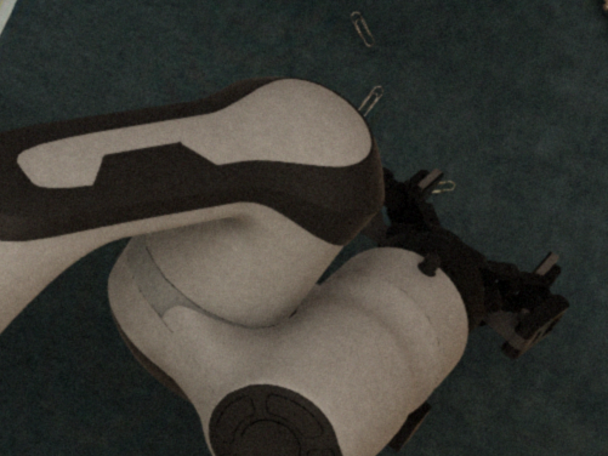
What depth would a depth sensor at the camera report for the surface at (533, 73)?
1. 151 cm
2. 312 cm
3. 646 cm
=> 1.
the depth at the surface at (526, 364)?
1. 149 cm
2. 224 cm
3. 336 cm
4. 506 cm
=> 1.
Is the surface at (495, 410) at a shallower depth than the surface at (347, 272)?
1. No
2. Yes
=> 1.
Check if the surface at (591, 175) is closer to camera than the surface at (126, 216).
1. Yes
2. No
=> 2.
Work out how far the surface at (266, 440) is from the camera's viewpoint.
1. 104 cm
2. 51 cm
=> 1.
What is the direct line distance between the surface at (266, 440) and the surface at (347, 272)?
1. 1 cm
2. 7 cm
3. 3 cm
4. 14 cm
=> 4.
